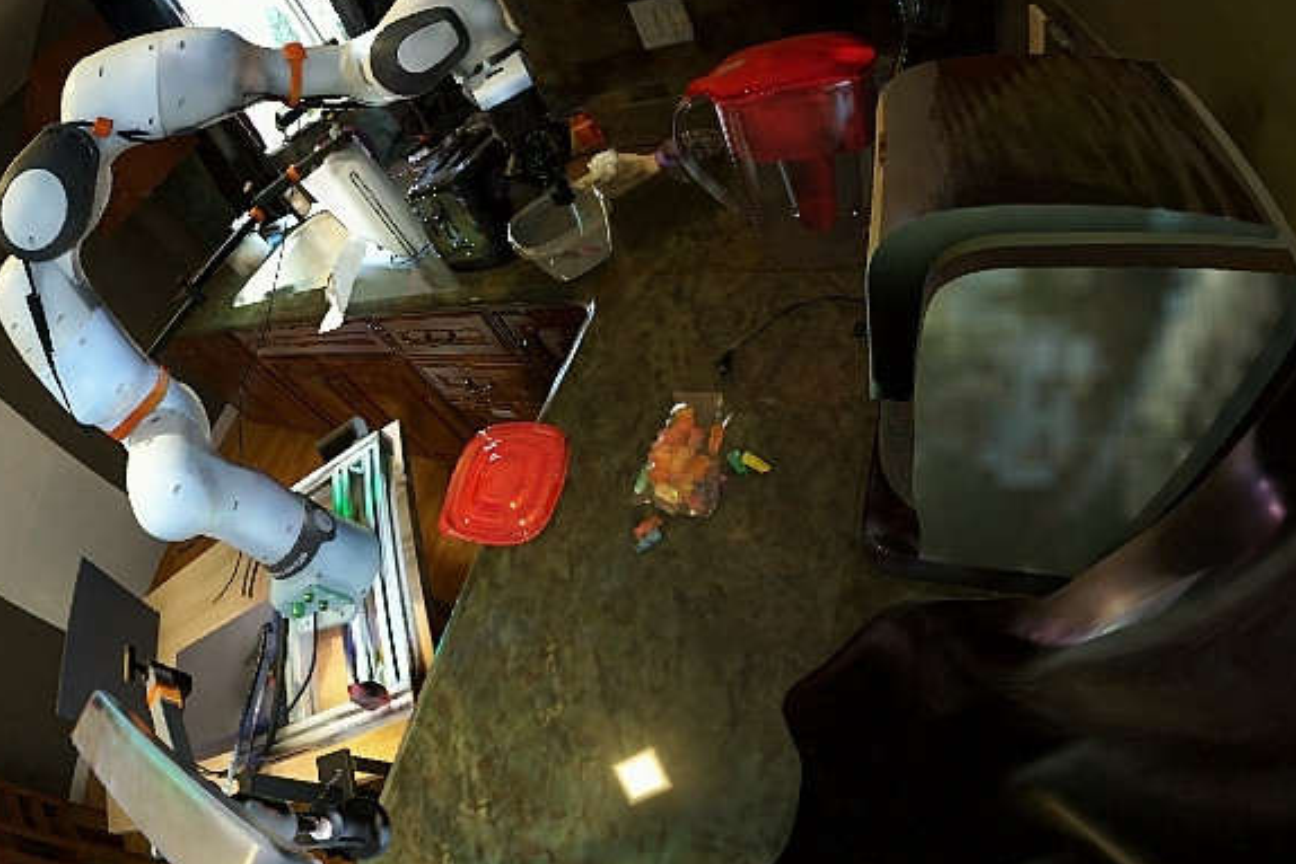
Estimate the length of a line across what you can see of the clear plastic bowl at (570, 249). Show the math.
Physical size ~ 14.9 cm
Edge pixels: (525, 259), (611, 201)
Size in pixels = sqrt((611 - 525)**2 + (259 - 201)**2) = 104 px
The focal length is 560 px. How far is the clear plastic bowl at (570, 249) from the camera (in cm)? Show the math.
Distance = focal length * physical size / size in pixels = 560 * 14.9 / 104 = 80.2 cm
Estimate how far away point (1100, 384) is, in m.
0.18
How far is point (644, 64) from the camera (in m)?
1.06
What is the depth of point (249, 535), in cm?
56.3
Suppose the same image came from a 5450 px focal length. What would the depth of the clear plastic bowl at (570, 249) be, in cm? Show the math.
Distance = focal length * physical size / size in pixels = 5450 * 14.9 / 104 = 780.8 cm
